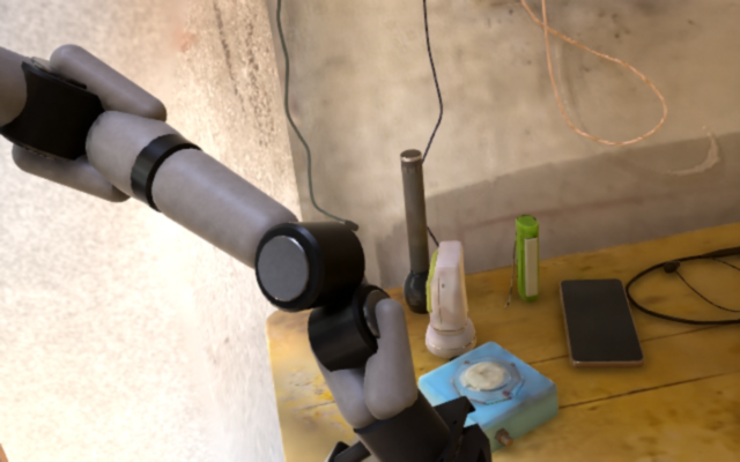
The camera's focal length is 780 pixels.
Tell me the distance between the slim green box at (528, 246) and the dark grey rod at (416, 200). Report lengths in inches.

About 6 inches.

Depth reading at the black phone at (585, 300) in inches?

About 37 inches.

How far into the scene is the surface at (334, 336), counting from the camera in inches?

About 22 inches.

